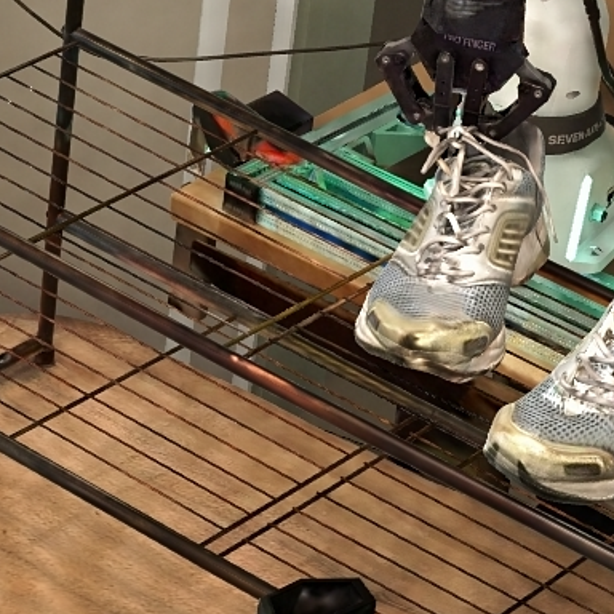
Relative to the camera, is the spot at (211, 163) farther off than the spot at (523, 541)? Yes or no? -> Yes.
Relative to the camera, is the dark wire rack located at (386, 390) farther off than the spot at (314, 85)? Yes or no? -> No.
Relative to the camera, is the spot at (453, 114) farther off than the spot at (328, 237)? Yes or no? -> No.
